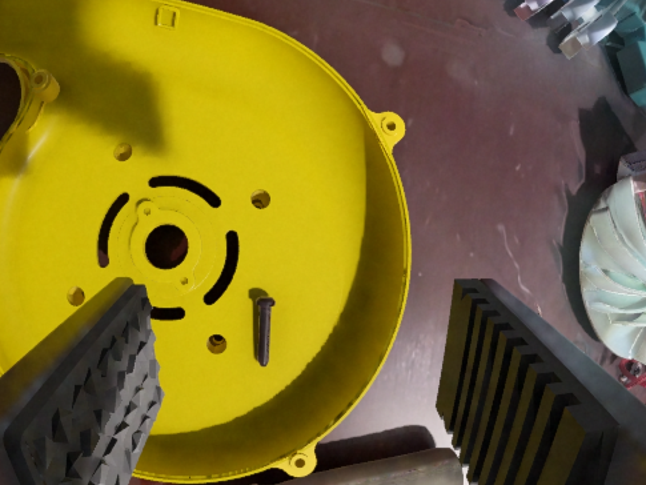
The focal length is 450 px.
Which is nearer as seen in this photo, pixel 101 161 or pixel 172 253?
pixel 101 161

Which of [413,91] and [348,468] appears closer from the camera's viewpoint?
[348,468]

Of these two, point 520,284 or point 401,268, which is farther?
point 520,284

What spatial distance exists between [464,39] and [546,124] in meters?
0.06

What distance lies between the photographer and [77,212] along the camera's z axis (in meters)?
0.14

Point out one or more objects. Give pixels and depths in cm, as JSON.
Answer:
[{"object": "grey handled screwdriver", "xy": [410, 471], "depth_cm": 16.8}, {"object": "yellow fan housing", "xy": [124, 60], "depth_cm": 15.2}]

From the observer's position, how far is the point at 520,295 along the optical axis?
0.21 m

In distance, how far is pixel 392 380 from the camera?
190mm

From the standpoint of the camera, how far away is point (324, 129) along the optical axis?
0.543 ft

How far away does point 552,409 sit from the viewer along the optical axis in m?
0.04

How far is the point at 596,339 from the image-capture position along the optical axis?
21.6 cm

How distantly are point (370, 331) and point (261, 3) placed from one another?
15.3cm

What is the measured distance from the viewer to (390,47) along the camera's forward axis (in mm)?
202

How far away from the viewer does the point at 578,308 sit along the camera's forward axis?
0.704ft

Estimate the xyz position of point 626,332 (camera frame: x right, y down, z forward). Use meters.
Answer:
(0.164, 0.048, 0.203)

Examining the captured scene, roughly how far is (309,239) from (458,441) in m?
0.11

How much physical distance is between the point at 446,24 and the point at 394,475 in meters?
0.21

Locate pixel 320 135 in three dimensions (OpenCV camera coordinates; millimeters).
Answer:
(-1, -40, 166)
